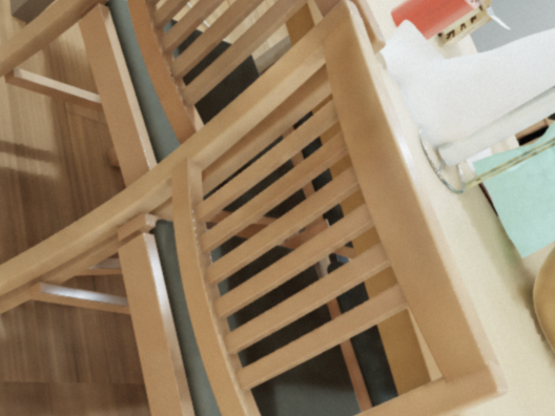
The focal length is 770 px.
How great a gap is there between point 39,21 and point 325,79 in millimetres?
653

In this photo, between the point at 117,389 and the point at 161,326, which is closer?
the point at 161,326

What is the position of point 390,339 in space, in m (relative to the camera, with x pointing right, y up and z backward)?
(0.144, -0.168, -0.985)

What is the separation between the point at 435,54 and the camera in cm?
120.3

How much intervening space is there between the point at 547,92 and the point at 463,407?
1.854 feet

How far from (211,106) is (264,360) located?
2.100 ft

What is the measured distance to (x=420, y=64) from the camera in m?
1.203

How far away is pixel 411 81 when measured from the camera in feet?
3.953

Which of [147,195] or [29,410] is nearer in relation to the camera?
[147,195]

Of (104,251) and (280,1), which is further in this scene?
(104,251)

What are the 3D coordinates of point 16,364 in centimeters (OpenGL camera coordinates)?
(-45.8, -27.3, -135.6)

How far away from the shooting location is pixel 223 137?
39.68 inches

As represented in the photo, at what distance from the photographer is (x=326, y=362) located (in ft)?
4.247

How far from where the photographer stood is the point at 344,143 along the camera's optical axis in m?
0.815

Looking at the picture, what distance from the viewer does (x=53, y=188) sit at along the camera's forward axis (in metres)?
1.625

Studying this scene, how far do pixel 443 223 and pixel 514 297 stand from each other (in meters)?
0.195

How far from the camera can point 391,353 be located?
38.55 inches
